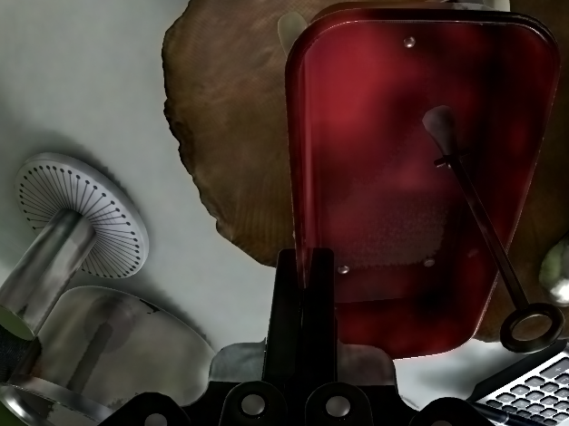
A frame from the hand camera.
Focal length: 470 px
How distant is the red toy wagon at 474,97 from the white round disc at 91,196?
As the crow flies, the white round disc at 91,196 to the red toy wagon at 474,97 is 231mm.

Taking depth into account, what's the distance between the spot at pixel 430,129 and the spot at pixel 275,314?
The distance from the spot at pixel 430,129 to the spot at pixel 275,314 is 53mm.

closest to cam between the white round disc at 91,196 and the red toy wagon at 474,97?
For the white round disc at 91,196 versus the red toy wagon at 474,97, closer to the camera is the red toy wagon.

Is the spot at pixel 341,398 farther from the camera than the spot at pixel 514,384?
no

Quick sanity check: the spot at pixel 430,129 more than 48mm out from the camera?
yes

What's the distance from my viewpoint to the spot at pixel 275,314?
Along the camera's viewing axis, the spot at pixel 275,314 is 100mm out.

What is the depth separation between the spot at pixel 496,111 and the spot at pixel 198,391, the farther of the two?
Seen from the camera, the spot at pixel 198,391 lies further off than the spot at pixel 496,111 by about 236mm.

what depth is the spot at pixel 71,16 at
The camera sees the spot at pixel 71,16 at a depth of 195mm.

